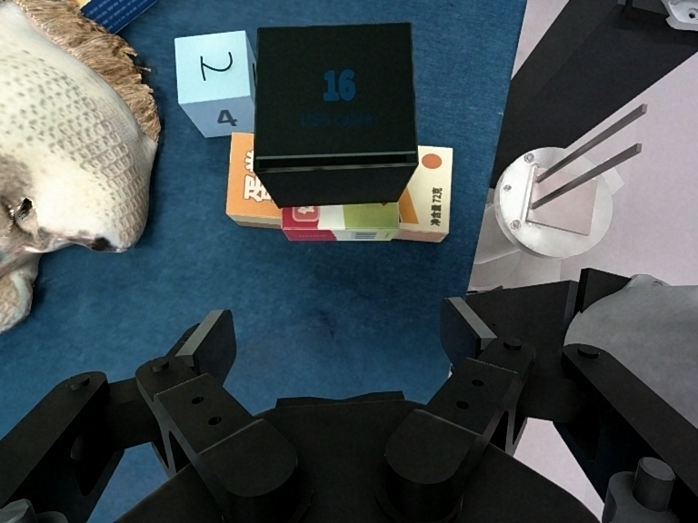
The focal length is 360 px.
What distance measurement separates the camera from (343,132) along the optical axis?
22.7 centimetres

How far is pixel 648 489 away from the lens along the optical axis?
63 mm

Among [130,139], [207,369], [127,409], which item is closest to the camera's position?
[127,409]

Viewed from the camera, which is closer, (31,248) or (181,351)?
(181,351)

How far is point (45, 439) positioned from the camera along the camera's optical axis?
7.5 cm

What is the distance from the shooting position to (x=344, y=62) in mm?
234

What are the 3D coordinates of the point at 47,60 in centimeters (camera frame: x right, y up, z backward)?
(-27.2, 18.2, -32.5)

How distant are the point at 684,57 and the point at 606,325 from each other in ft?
1.43

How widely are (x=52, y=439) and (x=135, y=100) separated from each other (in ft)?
1.34

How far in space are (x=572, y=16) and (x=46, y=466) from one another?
0.78m

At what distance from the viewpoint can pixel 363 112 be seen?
23.0cm

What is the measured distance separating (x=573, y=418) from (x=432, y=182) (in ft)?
0.94

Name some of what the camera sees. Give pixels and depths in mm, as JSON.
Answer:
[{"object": "black box", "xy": [356, 144], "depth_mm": 226}, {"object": "cookie box", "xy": [344, 220], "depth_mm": 305}]

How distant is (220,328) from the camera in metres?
0.13

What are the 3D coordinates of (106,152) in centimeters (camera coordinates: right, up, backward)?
(-23.7, 10.6, -35.2)

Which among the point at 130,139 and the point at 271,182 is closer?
the point at 271,182

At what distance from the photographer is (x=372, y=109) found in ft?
0.75

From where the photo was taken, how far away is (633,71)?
543 millimetres
